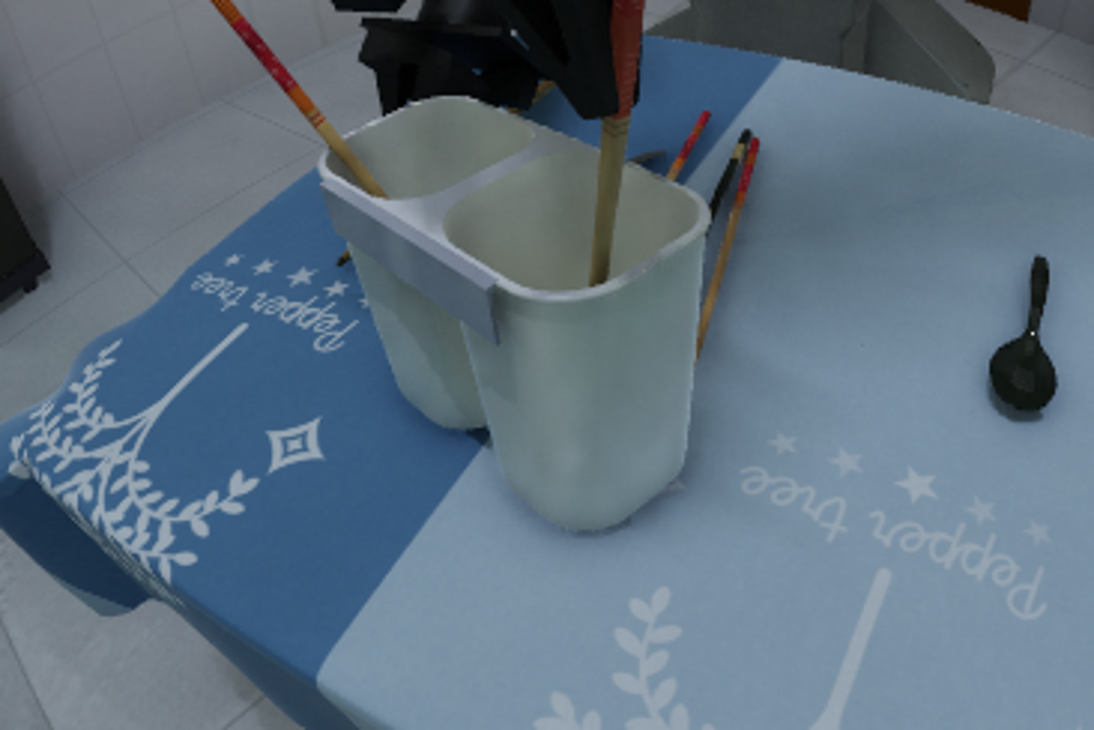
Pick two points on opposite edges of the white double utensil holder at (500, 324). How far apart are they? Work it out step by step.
Real size ≈ 14.0 cm
Edge pixels: (337, 235), (693, 385)
Size in the image = √((693 − 337)² + (385 − 235)²) = 386 px
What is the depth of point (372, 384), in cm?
38.0
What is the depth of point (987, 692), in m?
0.251
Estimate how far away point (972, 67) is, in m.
0.902
